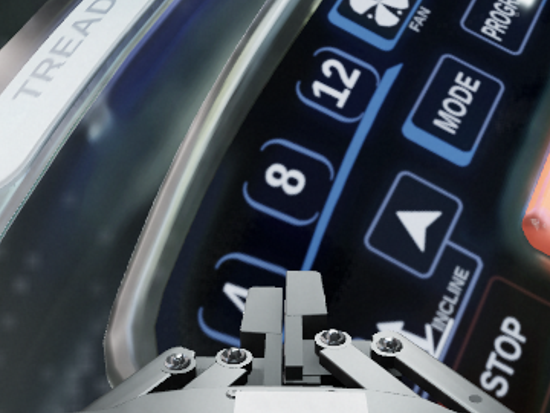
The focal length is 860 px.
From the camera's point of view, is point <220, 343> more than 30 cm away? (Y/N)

N

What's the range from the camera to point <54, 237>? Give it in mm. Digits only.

307

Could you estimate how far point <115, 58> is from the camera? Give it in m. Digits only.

0.342

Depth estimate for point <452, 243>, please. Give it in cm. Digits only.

24.8

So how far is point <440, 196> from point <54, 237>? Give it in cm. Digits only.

13.9

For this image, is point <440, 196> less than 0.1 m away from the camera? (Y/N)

N

